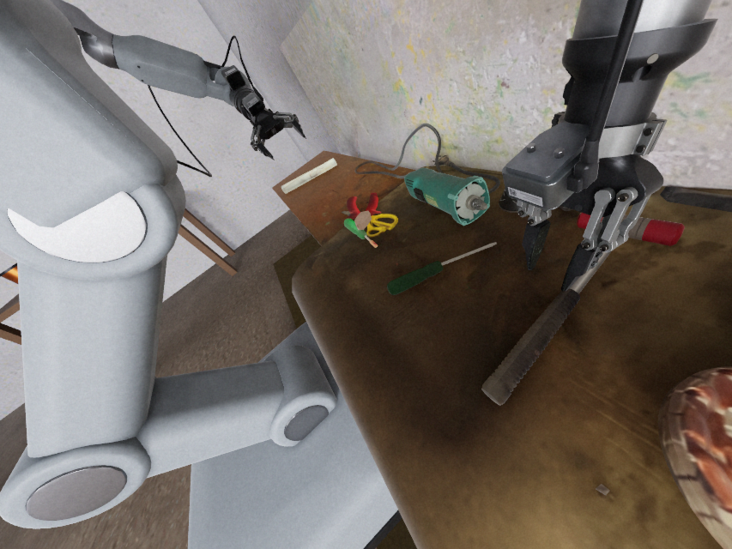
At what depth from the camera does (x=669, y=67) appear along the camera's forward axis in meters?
0.12

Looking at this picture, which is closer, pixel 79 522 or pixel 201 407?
pixel 201 407

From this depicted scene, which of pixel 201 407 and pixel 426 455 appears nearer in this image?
pixel 426 455

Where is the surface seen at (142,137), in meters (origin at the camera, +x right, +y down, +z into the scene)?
(-0.259, -0.163, 0.344)

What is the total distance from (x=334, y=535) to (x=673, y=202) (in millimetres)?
754

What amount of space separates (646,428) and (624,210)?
181mm

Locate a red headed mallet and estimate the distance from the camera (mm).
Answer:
(545, 328), 256 mm

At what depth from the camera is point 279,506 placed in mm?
550

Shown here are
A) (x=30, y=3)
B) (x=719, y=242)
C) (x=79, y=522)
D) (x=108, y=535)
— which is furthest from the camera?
(x=79, y=522)

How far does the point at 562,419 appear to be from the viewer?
22.2 centimetres

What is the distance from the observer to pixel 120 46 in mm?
695

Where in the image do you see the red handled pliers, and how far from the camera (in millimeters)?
(362, 223), 592 millimeters

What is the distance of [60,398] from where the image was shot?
15.38 inches

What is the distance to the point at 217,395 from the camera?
22.21 inches

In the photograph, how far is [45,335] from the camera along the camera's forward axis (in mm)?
359

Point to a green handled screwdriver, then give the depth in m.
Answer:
[395,285], 0.421 m

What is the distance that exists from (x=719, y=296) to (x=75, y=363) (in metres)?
0.73

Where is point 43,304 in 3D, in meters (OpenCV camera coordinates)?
(-0.365, 0.034, 0.346)

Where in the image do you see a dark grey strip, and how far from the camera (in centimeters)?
[704, 197], 26.1 centimeters

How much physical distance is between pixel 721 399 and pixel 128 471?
723mm

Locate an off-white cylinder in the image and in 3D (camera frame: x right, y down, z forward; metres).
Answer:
(313,174), at (-0.197, -0.413, 1.111)

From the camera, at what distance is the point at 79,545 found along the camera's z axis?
1.15 meters
